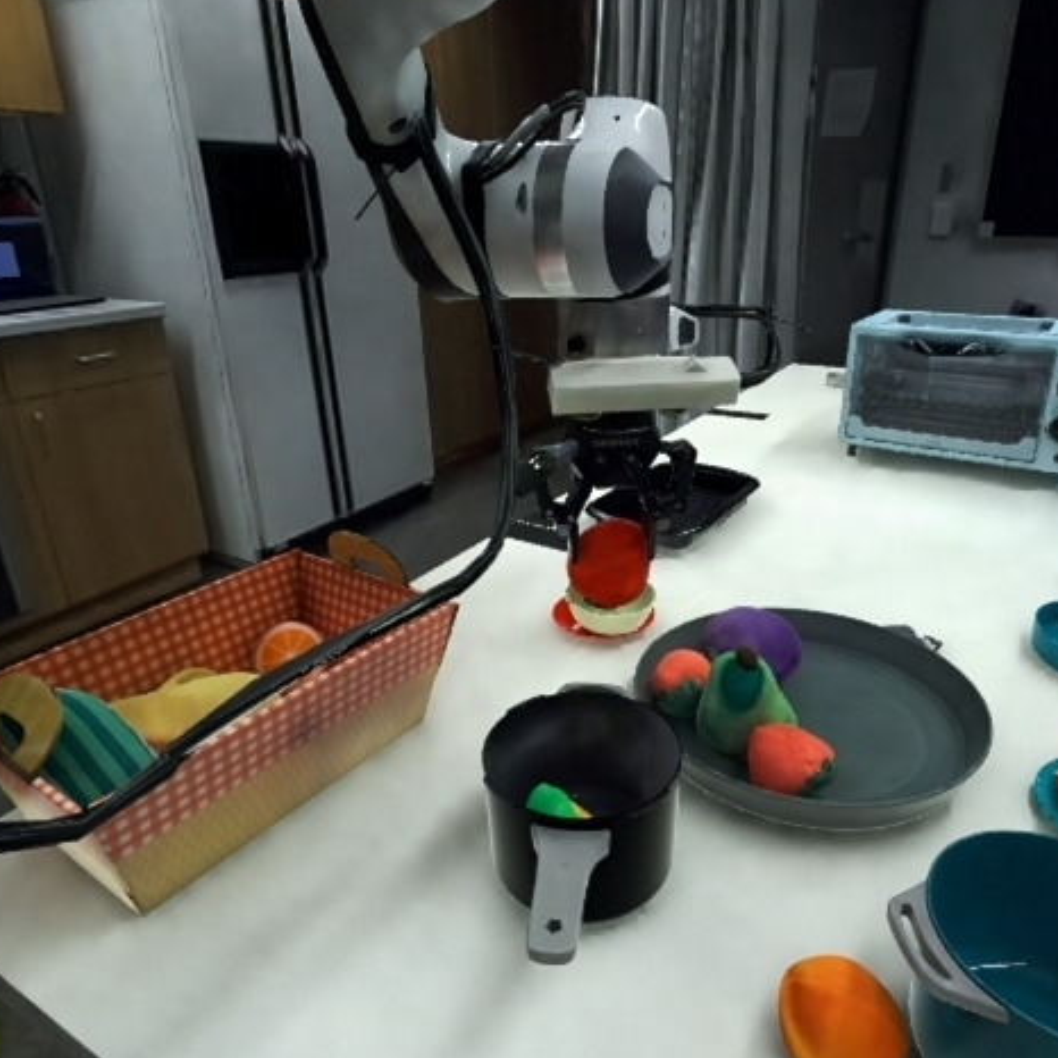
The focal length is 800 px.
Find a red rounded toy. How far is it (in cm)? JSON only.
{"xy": [623, 580], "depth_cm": 67.8}
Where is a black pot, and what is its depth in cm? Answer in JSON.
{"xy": [586, 872], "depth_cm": 37.6}
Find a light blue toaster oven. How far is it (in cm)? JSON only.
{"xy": [1013, 407], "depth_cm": 105.8}
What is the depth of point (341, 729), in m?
0.53
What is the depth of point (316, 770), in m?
0.52
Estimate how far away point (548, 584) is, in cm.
82.7
